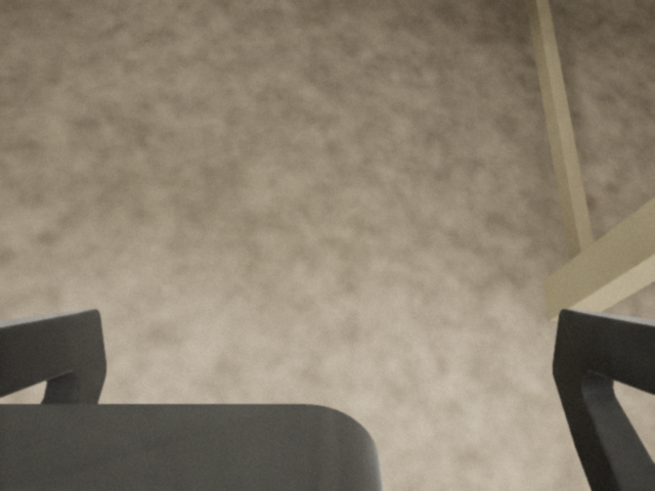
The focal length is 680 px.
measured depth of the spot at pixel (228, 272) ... 85.2 cm
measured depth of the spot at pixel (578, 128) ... 106.7 cm
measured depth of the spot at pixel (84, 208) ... 84.9 cm
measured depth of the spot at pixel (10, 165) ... 85.3 cm
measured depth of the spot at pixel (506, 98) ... 106.2 cm
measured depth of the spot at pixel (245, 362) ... 81.0 cm
